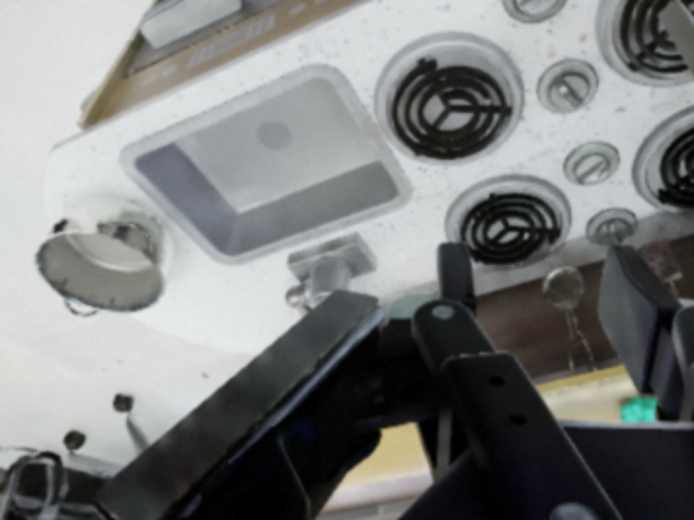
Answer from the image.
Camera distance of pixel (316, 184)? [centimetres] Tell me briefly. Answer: 72.9 cm from the camera.
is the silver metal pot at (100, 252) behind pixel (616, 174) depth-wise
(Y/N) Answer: Y.
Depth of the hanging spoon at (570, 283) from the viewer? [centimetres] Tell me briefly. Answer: 63.1 cm or so.
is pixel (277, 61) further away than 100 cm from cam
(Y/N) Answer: N.
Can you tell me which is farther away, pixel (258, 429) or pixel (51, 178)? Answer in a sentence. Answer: Pixel (51, 178) is deeper.
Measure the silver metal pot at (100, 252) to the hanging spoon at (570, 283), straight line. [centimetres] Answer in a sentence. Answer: They're about 52.2 cm apart.
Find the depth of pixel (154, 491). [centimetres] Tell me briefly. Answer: 7.7 cm, roughly.
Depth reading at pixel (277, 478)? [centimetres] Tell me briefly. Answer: Close to 8.3 cm.
